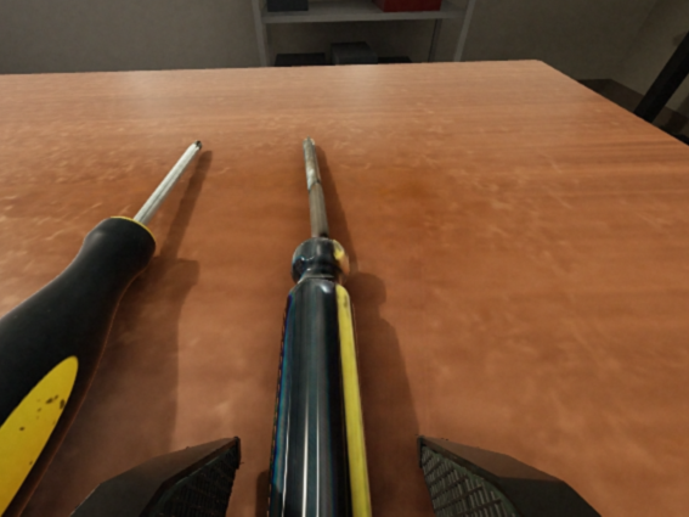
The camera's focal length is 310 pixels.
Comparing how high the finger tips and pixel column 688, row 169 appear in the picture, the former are lower.
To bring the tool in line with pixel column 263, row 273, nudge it left.
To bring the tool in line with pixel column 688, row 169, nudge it right.
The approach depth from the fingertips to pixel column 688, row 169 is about 78 millimeters.
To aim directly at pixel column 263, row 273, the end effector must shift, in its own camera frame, up.
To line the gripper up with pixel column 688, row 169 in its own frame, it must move 75 millimeters up.
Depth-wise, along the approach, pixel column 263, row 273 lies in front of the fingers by 40 millimeters.
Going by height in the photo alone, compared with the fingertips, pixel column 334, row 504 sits lower.
